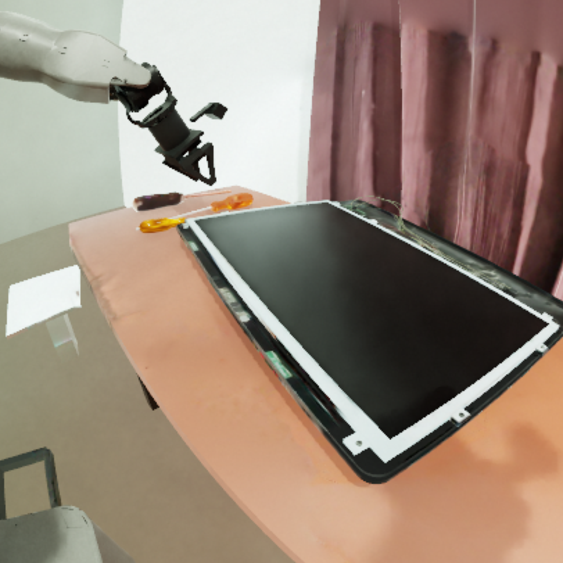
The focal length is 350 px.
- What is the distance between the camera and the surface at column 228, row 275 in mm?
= 382
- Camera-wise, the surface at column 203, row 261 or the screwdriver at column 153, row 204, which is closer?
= surface at column 203, row 261
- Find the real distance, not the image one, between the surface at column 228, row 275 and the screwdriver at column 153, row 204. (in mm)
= 390
